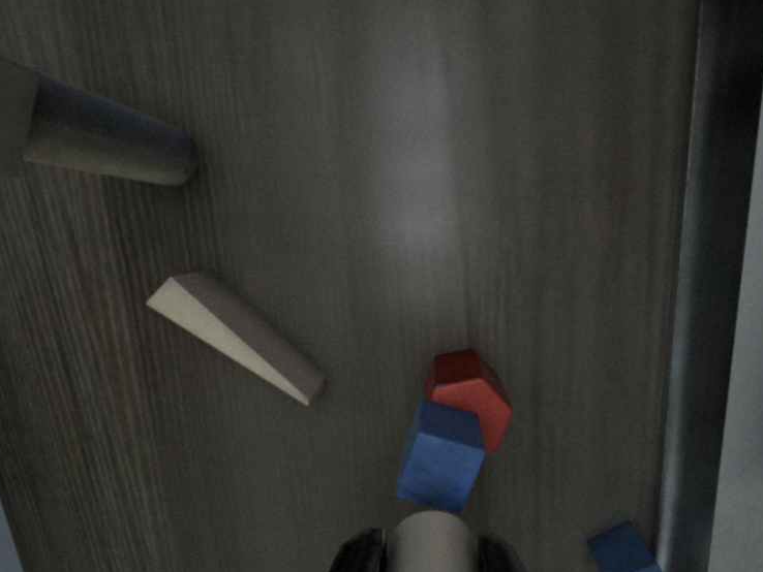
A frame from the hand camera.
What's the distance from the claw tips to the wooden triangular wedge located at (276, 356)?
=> 118 mm.
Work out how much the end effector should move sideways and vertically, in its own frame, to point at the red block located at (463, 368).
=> 16 mm to the right and 37 mm up.
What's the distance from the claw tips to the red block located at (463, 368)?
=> 80 mm.
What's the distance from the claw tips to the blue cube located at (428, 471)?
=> 29 mm.
